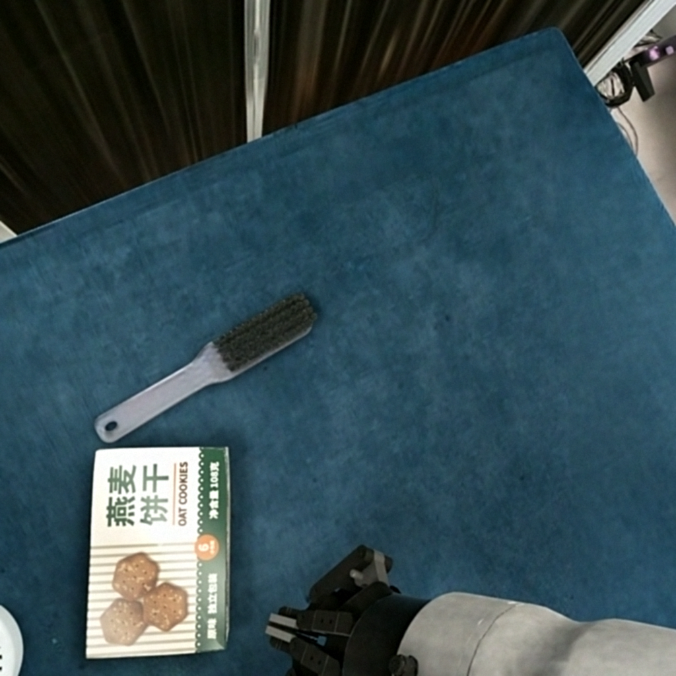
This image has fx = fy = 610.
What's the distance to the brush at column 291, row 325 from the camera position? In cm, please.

52.5

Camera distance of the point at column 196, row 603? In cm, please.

45.9

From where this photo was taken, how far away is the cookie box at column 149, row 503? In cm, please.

46.6

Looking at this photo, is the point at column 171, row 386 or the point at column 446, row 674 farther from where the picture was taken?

point at column 171, row 386

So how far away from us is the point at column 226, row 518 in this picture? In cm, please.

47.1

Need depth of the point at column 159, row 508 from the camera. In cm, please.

46.6

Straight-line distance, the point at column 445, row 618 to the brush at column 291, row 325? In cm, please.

28.9

